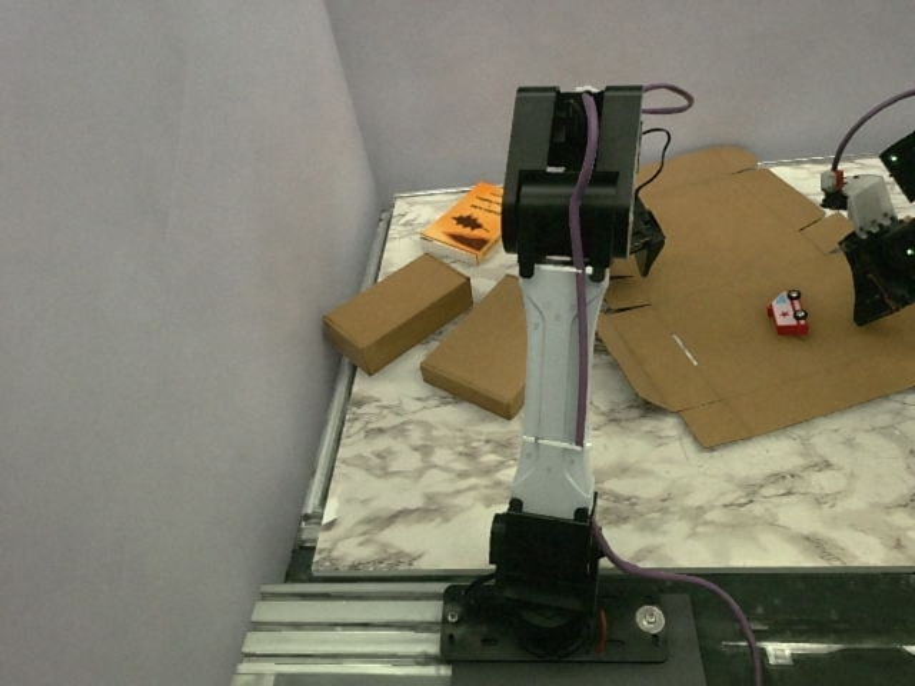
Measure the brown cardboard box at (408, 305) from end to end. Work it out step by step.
Real size ~ 19.7 cm
Opposite edges: (340, 351), (459, 271)
Size in the image = sqrt((459 - 340)**2 + (351 - 271)**2) = 143 px
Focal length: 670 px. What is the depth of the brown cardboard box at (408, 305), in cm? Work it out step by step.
Distance from the camera = focal length * real size / size in the image = 670 * 19.7 / 143 = 92.3 cm
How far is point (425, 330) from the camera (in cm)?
91.1
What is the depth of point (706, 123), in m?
1.107
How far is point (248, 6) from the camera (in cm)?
75.4
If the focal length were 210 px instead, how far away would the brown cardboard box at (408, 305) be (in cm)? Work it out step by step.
Distance from the camera = focal length * real size / size in the image = 210 * 19.7 / 143 = 28.9 cm
